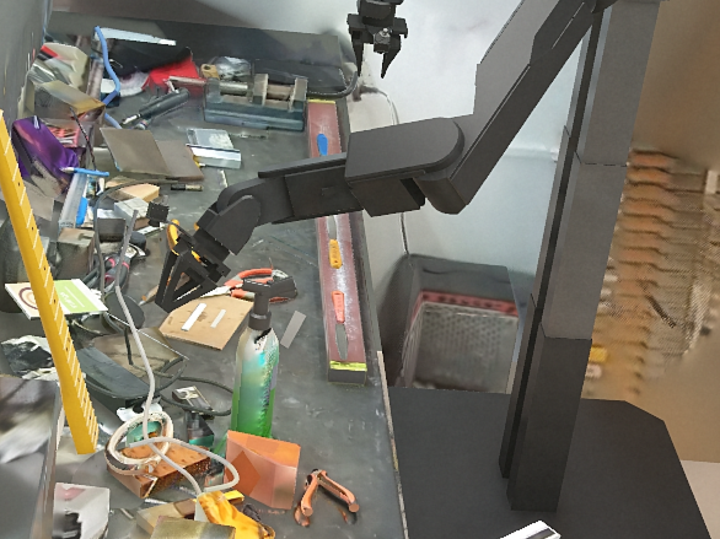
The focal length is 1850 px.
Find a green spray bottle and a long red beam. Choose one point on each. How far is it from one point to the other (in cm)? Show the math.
Green spray bottle: pixel (259, 373), depth ≈ 237.6 cm
Long red beam: pixel (343, 280), depth ≈ 279.9 cm
Difference in the image plane ≈ 17.4 cm
Depth difference = 279.9 - 237.6 = 42.3 cm
Total distance = sqrt(difference in the image plane^2 + depth difference^2) = sqrt(17.4^2 + 42.3^2) = 45.7 cm
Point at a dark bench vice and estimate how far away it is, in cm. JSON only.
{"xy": [289, 114], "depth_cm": 332.3}
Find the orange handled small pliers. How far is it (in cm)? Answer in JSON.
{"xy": [317, 476], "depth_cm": 236.7}
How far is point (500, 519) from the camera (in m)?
3.168
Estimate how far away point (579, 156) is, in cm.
289.4
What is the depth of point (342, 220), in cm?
297.2
